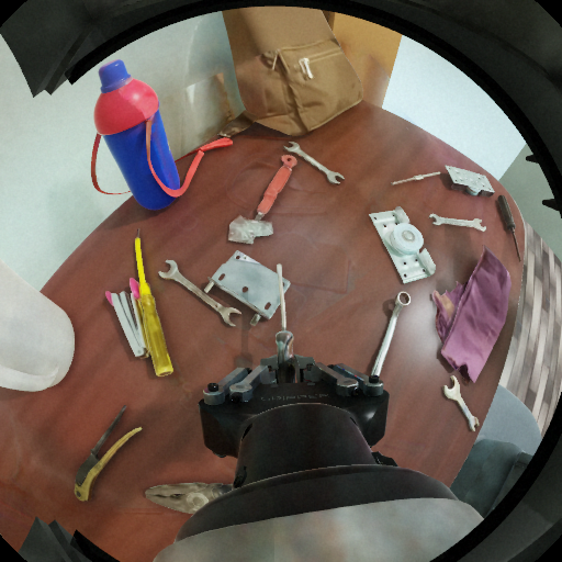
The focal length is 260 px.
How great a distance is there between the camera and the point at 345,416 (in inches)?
3.28

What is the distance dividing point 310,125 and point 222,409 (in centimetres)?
46.2

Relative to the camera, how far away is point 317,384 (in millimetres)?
133

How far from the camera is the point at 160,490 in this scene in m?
0.186

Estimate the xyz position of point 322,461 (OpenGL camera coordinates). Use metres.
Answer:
(0.010, -0.044, -0.052)

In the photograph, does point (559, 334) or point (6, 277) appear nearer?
point (6, 277)

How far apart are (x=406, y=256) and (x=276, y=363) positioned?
241mm

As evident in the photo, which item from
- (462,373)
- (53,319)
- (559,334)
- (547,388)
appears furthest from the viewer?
(559,334)

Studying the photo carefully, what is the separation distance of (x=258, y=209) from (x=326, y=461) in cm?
32.1

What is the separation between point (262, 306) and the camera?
0.946 ft

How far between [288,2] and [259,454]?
85 mm

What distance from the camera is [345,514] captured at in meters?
0.024

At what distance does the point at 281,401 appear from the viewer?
11.4cm

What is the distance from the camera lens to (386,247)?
12.83 inches

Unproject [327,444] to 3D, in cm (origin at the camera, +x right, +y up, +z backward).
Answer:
(1.3, -4.4, -6.0)

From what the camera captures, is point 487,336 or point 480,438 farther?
point 480,438

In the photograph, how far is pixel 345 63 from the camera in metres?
0.407
